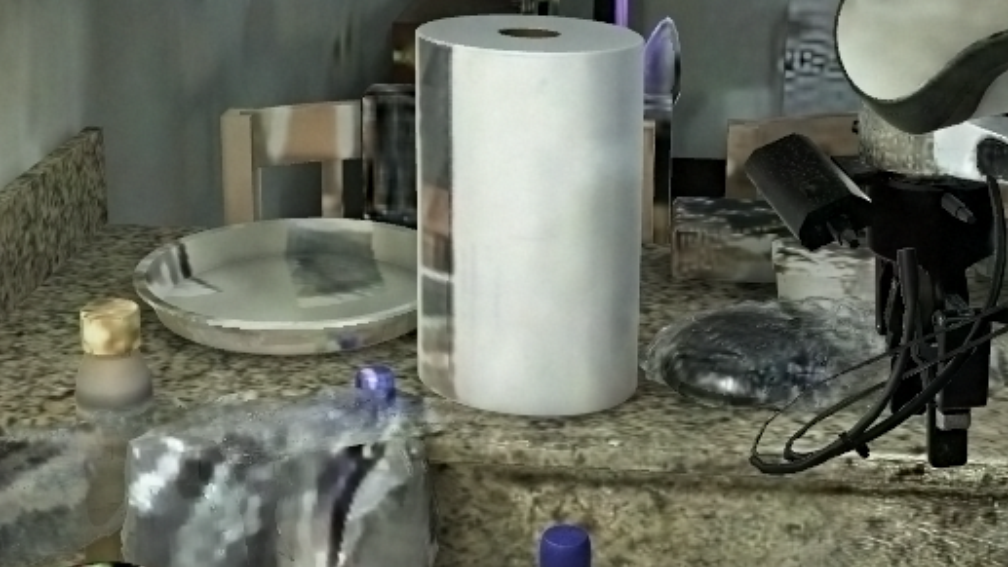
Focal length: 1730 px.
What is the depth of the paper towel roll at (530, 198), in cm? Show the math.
Physical size ≈ 31.1 cm
Endpoints: (530, 15), (530, 416)
Apparent size = 416 − 15 = 401 px
Distance = focal length × physical size ÷ apparent size = 1730 × 31.1 ÷ 401 = 134.2 cm
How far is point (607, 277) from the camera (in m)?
1.315
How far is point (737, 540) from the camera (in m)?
1.300
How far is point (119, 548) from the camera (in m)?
1.264
